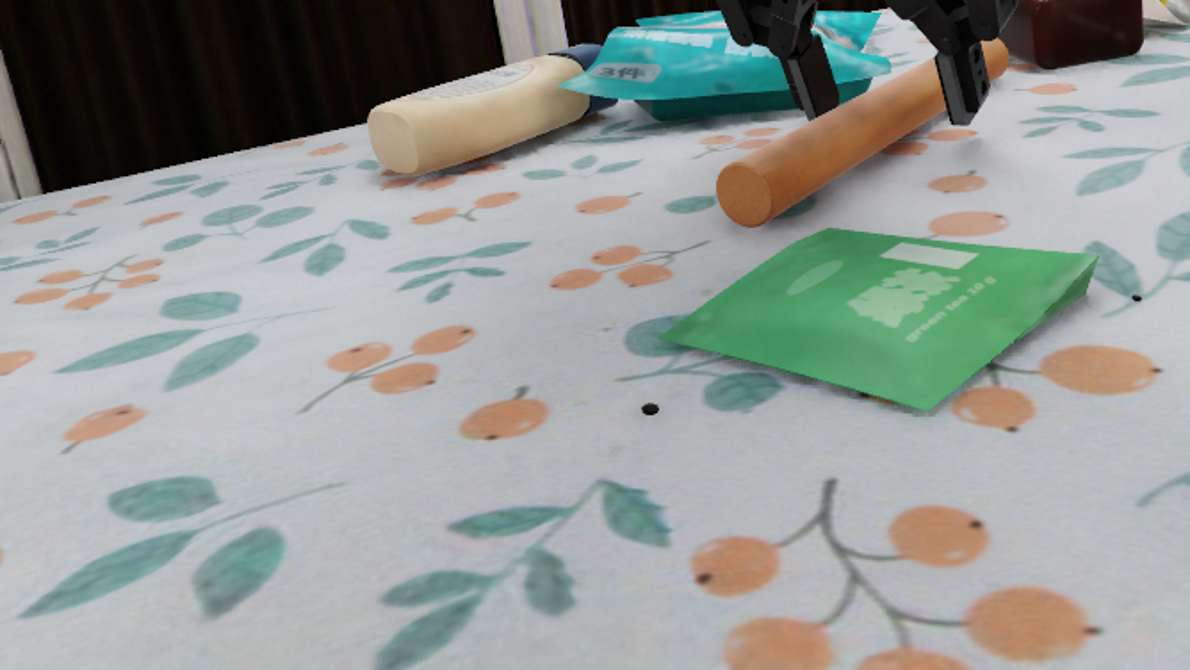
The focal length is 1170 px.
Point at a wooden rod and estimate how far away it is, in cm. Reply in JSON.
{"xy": [804, 152], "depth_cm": 46.3}
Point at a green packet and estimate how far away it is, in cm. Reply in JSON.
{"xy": [807, 300], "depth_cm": 34.5}
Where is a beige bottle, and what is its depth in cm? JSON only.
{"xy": [489, 102], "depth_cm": 60.9}
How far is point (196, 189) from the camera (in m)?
0.663
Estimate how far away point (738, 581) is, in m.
0.235
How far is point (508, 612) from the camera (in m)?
0.237
